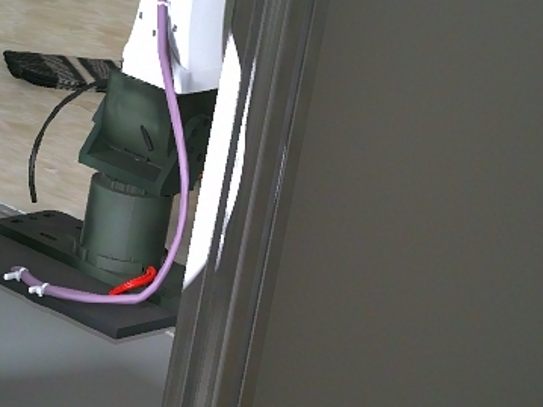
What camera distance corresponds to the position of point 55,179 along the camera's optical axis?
2.409 metres

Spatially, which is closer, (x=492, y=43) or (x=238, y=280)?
(x=238, y=280)

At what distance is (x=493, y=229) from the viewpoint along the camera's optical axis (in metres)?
1.957

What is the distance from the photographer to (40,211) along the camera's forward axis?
2.323 m

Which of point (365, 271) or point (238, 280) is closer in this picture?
point (238, 280)

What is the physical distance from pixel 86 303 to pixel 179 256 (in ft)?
0.602

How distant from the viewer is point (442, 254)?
1916 millimetres

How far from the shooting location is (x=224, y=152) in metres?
1.683

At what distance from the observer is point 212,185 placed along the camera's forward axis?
1.692 m

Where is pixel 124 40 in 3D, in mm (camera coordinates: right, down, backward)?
(-144, -160, -2879)

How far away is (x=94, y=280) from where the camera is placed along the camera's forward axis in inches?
84.94

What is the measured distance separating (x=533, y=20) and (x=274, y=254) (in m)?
0.300

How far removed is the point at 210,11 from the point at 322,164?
390 mm

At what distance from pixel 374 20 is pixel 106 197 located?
1.442 feet

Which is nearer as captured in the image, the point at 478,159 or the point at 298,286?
the point at 298,286

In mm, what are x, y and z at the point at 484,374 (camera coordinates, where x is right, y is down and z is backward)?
(146, 117, -2011)

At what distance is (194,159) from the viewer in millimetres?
2156

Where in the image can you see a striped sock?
(26,61)
